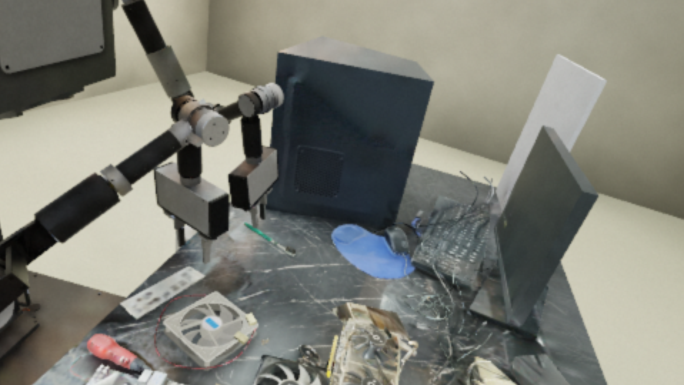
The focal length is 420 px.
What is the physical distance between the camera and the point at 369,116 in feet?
3.455

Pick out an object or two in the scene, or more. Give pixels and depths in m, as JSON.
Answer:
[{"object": "graphics card", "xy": [356, 384], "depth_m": 0.610}, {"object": "dark desktop computer case", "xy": [322, 119], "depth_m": 1.048}, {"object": "grey computer fan", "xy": [210, 327], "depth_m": 0.731}, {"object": "black monitor", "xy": [561, 191], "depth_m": 0.779}]

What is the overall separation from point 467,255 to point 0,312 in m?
0.990

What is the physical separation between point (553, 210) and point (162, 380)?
72.2cm

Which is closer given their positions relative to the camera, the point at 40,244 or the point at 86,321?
the point at 40,244

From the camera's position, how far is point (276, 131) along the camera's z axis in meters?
1.056

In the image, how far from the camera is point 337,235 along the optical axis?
1.102 m

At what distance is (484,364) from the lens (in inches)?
31.13

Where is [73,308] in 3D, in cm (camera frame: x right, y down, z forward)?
(-76.0, 32.9, 115.3)

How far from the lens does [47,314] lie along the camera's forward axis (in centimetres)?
111.8

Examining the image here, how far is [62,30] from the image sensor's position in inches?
25.69

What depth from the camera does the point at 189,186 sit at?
73.9 centimetres

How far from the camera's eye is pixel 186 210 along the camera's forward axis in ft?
2.488

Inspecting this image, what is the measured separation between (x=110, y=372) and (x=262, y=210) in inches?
19.59

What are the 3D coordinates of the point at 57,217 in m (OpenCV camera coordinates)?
(-0.376, 0.033, 0.544)

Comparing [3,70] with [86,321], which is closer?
[3,70]

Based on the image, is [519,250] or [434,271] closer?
[519,250]

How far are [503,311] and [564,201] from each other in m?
0.337
